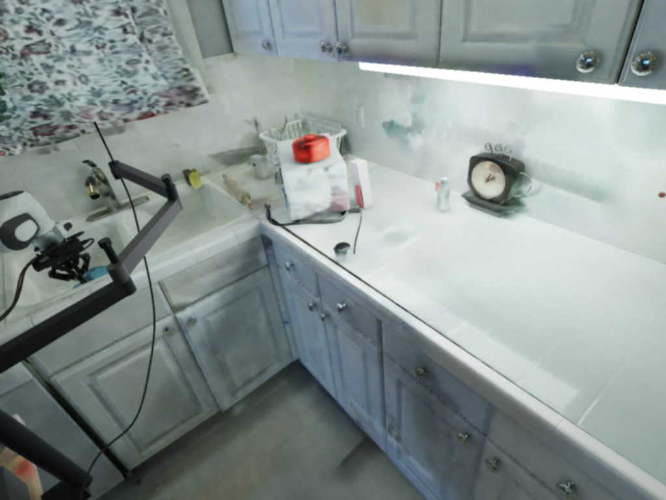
**How far from the camera would you say the point at x=463, y=312 is?**
The point at x=463, y=312 sits about 0.90 m away.

**Give me the range from the camera to the point at x=199, y=414.**
About 1.59 m from the camera.

**From where this photo was taken, how far away is the base cabinet door at x=228, y=334?**
1.49 m.

**Does the point at x=331, y=193 appear closer to the camera than the point at x=573, y=246 in this picture? True or false?**
False.

